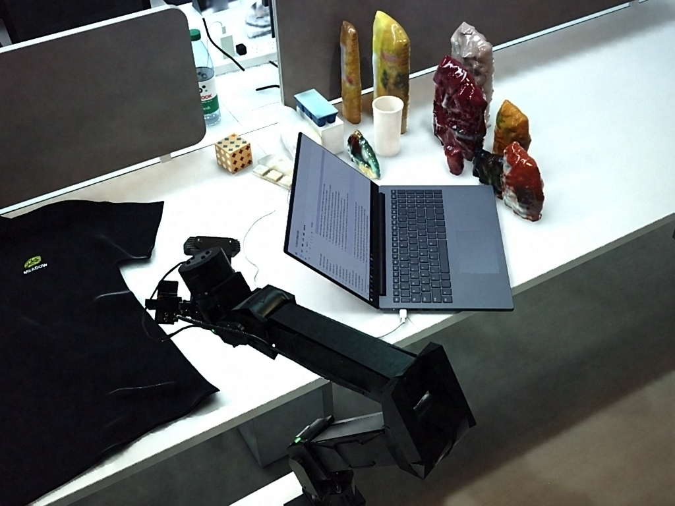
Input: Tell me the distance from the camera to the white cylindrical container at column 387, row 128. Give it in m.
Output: Approx. 1.67m.
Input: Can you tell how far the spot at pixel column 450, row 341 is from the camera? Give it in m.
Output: Approx. 2.31m.
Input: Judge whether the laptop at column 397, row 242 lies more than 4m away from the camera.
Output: No.
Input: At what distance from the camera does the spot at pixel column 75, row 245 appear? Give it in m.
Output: Approx. 1.54m.
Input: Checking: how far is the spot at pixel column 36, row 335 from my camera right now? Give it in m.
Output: Approx. 1.34m.
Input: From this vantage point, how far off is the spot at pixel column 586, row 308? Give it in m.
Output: Approx. 2.39m.
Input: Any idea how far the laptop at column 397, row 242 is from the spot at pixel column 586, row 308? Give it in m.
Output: Approx. 1.12m.
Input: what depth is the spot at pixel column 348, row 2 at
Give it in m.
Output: Approx. 1.72m.
